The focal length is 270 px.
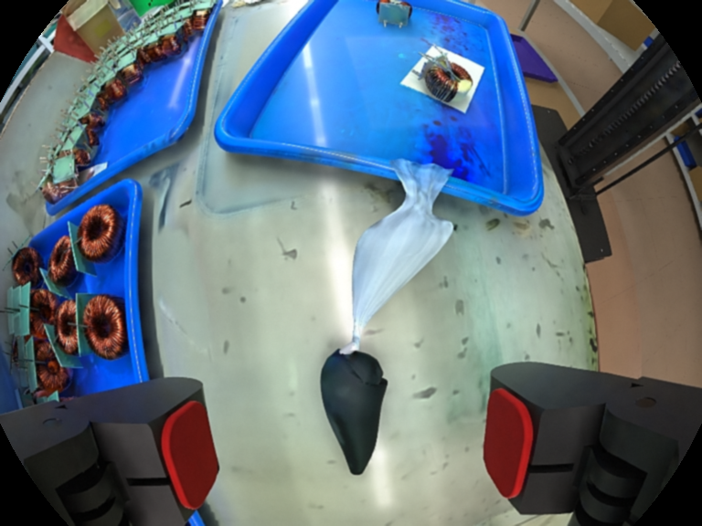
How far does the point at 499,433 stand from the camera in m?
0.062

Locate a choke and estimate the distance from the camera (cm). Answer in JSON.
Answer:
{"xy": [91, 112], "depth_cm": 17.1}

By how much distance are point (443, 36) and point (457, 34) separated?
2.7 centimetres

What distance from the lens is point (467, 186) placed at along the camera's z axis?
0.150 meters

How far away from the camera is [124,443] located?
0.126 feet

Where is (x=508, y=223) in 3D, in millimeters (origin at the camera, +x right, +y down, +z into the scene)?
(120, -30, 177)

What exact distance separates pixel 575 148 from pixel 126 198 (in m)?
0.886

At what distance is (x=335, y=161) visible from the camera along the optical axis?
0.509 ft

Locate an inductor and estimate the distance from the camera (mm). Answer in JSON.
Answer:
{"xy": [102, 329], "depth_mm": 137}

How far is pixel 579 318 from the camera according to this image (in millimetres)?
161

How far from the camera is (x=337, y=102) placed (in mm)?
194

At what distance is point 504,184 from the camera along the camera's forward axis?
0.590 ft

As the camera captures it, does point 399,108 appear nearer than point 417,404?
No

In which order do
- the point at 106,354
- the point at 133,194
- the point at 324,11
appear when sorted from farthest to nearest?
the point at 324,11
the point at 133,194
the point at 106,354

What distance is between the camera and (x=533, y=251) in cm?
17.2

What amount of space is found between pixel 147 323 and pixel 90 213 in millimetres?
109

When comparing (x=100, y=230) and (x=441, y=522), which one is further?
(x=100, y=230)

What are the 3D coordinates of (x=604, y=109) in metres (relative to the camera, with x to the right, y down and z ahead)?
(0.576, -0.350, 0.330)

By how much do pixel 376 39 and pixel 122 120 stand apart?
1.016ft
